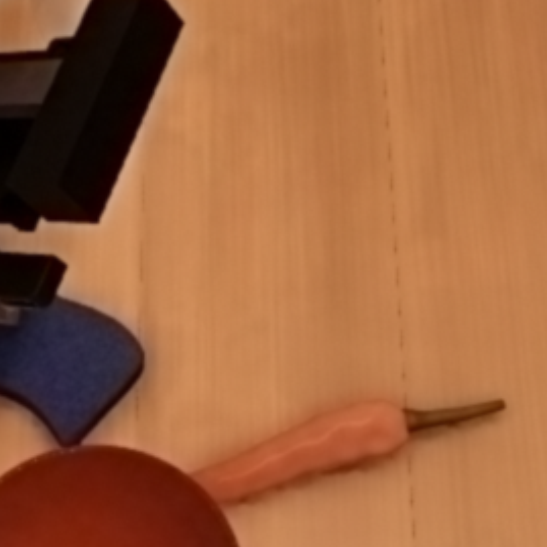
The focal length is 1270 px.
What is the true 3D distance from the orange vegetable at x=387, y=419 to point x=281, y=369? about 2.9 inches
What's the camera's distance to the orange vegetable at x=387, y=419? about 27.4 inches
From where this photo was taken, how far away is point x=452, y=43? about 33.8 inches
